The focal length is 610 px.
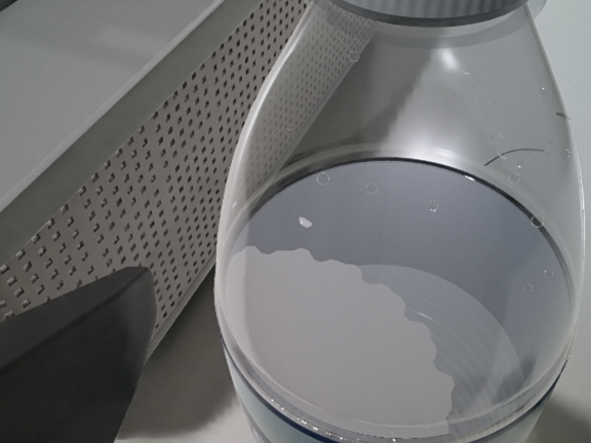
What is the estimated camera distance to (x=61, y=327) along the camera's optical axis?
8.0 cm

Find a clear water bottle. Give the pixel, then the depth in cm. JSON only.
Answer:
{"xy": [405, 173], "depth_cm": 6.8}

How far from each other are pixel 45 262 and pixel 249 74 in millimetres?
116

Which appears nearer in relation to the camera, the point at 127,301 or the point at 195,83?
the point at 127,301

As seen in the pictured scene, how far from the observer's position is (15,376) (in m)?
0.071

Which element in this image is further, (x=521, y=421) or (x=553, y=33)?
(x=553, y=33)

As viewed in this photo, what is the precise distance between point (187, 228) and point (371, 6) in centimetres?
19.4

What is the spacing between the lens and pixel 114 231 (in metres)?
0.197

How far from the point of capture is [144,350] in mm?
105

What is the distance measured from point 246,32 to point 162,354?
13.6 centimetres

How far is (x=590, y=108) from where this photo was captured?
352mm

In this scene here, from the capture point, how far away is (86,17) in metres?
0.442

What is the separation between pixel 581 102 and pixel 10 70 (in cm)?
35.6

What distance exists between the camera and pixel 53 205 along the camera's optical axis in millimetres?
163

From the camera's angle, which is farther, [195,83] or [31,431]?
[195,83]

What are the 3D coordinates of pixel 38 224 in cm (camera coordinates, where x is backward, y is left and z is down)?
(-16.0, 6.5, 0.1)

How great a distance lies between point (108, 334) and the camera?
91 mm

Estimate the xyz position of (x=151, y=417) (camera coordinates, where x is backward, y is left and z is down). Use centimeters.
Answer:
(-24.3, 5.6, 7.7)
